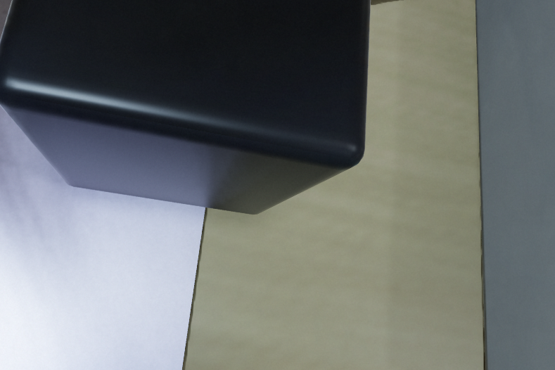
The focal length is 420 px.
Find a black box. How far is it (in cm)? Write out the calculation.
Location: (255, 43)
Edge pixels: (7, 13), (369, 27)
Apparent size = √((369 - 7)² + (27 - 13)²) = 362 px
Actual size ≈ 9.7 cm
Distance from the camera = focal length · actual size / apparent size = 420 · 9.7 / 362 = 11.3 cm
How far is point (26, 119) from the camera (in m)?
0.110
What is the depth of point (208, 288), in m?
0.218
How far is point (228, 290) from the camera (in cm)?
22.0
